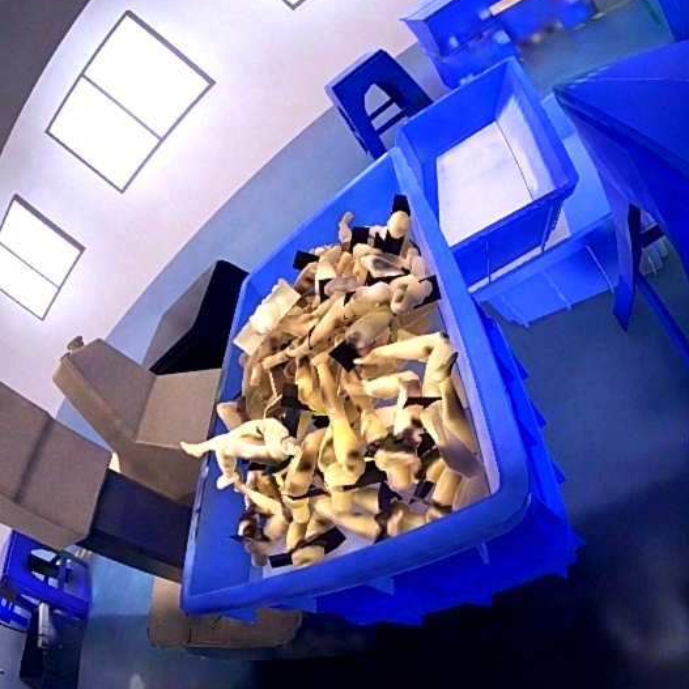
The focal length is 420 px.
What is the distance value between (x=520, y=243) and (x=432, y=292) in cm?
35.2

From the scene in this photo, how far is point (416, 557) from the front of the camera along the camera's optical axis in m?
0.24

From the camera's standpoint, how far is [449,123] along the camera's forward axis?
1154mm

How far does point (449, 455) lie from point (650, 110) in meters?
0.38

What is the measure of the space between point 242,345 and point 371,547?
0.30 m

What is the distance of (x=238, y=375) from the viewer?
654 mm

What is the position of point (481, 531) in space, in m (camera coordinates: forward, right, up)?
(0.221, 0.081, -0.109)

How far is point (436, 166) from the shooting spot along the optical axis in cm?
118.7

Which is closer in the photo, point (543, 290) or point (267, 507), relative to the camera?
point (267, 507)

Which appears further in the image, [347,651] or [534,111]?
[534,111]

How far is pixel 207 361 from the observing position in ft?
2.89

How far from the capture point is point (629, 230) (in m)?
0.46

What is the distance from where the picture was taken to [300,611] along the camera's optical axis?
0.52m

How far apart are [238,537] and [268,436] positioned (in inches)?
5.98

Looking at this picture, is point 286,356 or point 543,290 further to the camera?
point 543,290

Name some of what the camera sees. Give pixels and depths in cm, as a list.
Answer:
- cream doll legs (238, 442): 41.6 cm

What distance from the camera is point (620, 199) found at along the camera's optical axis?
0.43 meters

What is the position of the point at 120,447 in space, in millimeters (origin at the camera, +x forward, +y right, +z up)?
(698, -422, -193)
